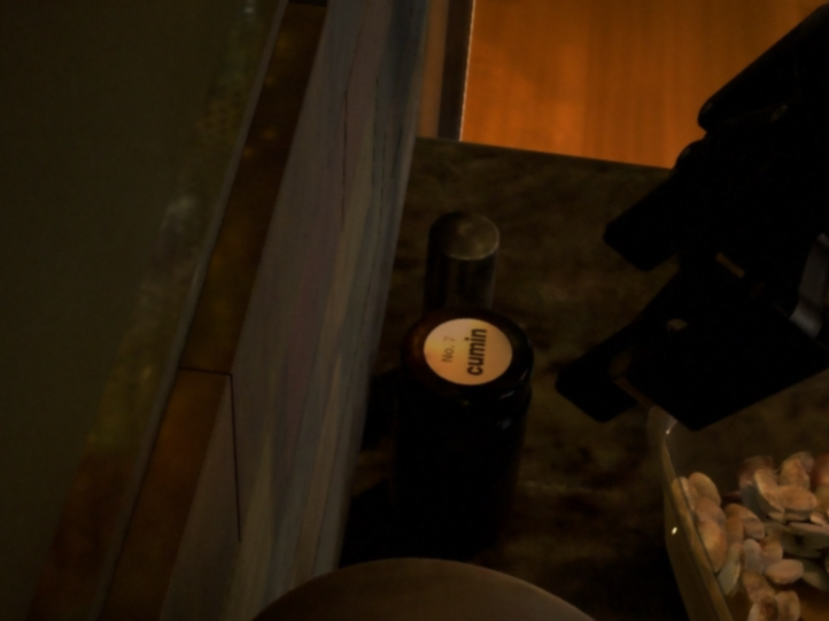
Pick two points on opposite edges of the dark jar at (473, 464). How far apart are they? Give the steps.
Actual size ≈ 4.7 cm
Opposite edges: (391, 456), (519, 470)
Apparent size = sqrt((519 - 391)^2 + (470 - 456)^2) = 129 px
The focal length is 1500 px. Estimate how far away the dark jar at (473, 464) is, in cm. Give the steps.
Distance = focal length * actual size / apparent size = 1500 * 4.7 / 129 = 54.7 cm
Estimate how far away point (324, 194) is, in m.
0.35
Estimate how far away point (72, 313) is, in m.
0.21
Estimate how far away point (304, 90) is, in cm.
29.9
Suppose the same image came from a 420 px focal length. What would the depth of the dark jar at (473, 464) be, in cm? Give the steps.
Distance = focal length * actual size / apparent size = 420 * 4.7 / 129 = 15.3 cm
